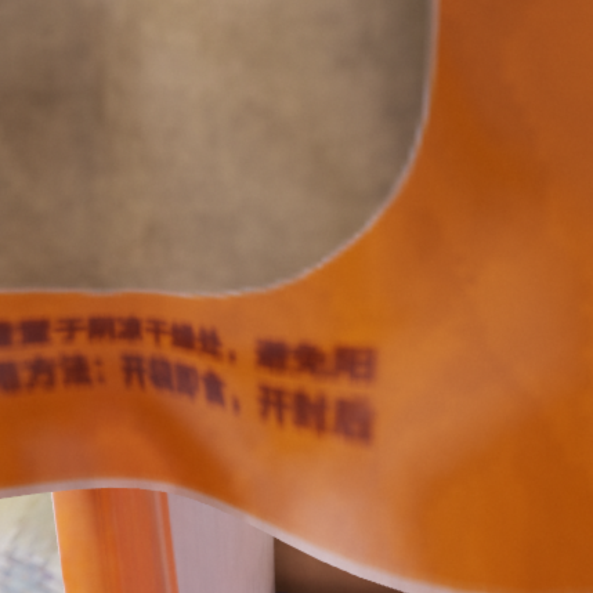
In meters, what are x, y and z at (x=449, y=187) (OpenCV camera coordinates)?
(0.007, -0.005, 0.079)

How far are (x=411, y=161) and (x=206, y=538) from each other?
0.122 metres

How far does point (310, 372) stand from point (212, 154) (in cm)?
1.5

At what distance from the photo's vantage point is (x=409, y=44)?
73 millimetres

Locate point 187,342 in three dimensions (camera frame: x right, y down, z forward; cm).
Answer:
(-0.6, 0.2, 8.8)

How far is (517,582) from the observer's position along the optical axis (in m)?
0.086

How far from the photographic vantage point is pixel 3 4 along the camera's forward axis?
0.235 ft

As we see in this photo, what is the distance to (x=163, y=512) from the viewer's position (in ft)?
0.575

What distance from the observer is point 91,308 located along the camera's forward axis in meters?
0.085

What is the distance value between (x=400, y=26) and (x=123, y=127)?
1.4 cm

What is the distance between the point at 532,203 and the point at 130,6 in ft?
0.072

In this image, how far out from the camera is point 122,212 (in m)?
0.081

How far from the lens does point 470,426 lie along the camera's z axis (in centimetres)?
8.6

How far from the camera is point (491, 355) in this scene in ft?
0.278

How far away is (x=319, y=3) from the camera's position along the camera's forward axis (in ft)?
0.234

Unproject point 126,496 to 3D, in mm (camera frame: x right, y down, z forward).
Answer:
(-16, 19, 162)
